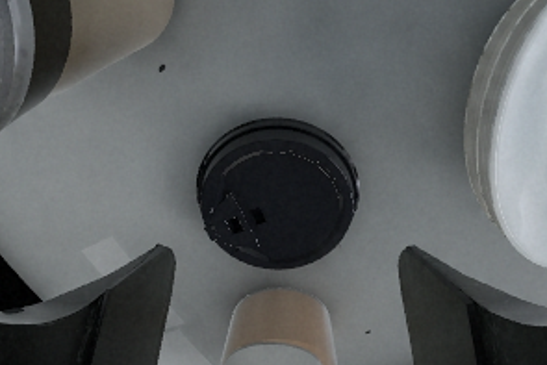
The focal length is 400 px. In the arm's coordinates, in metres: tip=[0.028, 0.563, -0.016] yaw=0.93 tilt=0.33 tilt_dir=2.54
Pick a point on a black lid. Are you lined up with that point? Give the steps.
Black lid: pixel (269, 201)
Going straight down, the gripper lands at: (286, 166)
Gap right in the image ≈ -0.009 m
Gap up in the image ≈ -0.020 m
Image right, in the arm's axes = (cos(yaw), sin(yaw)) = (cos(0.93), sin(0.93)) = (0.598, 0.802)
Image up, in the arm's axes = (-sin(yaw), cos(yaw)) = (-0.802, 0.598)
Move = gap right × image right + gap up × image up = -0.009 × (0.598, 0.802) + (-0.020) × (-0.802, 0.598) = (0.011, -0.019) m
Goal = tip + move = (0.028, 0.563) + (0.011, -0.019) = (0.039, 0.544) m
Length of the move = √(0.011² + (-0.019)²) = 0.022 m
Lined up (within 0.02 m)? 0.022 ≥ 0.02, so no
